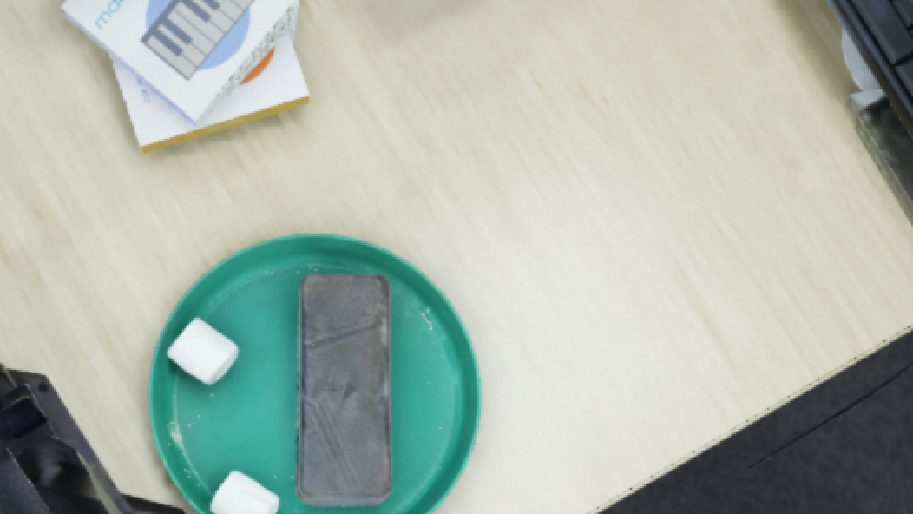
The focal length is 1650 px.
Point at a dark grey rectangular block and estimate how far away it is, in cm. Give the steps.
Pixel: (358, 369)
Opposite edges: (343, 274), (343, 506)
Span in the image = 506 − 274 = 232 px
Real span ≈ 12.8 cm
Distance = focal length × real span ÷ span in the image = 1650 × 12.8 ÷ 232 = 91.0 cm
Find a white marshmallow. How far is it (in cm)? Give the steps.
Pixel: (209, 355)
Opposite edges: (179, 335), (228, 369)
Span in the image = √((228 − 179)² + (369 − 335)²) = 60 px
Real span ≈ 3.4 cm
Distance = focal length × real span ÷ span in the image = 1650 × 3.4 ÷ 60 = 93.5 cm
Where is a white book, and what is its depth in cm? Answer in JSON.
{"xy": [282, 70], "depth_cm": 94.0}
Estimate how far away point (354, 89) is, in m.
0.967
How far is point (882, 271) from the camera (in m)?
0.963
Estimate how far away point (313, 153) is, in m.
0.961
